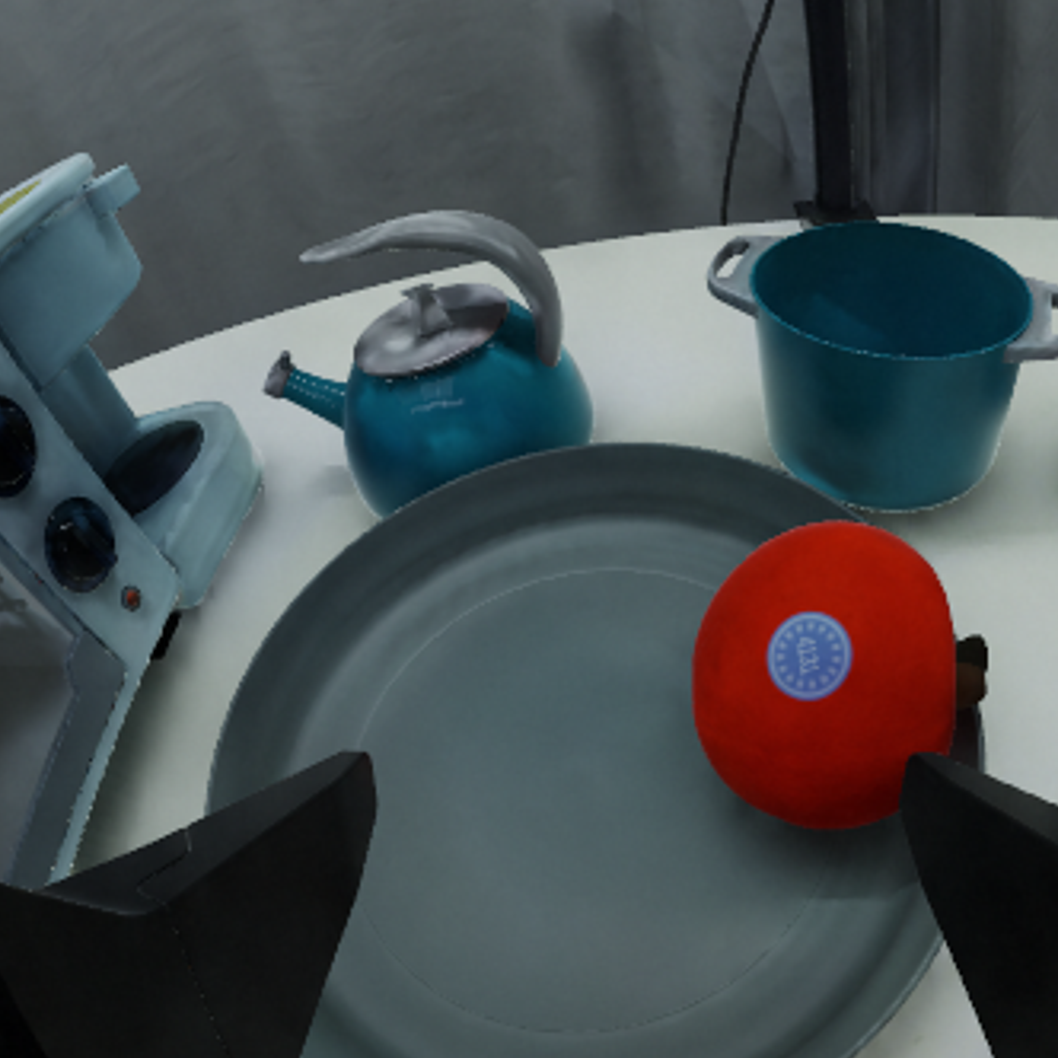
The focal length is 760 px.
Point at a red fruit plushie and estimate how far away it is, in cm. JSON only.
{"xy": [826, 619], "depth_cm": 17.6}
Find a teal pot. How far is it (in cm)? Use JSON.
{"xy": [935, 339], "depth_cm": 32.5}
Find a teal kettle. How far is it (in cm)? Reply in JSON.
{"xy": [390, 450], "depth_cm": 29.8}
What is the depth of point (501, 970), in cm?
21.4
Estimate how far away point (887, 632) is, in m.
0.172
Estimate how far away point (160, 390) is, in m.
0.489
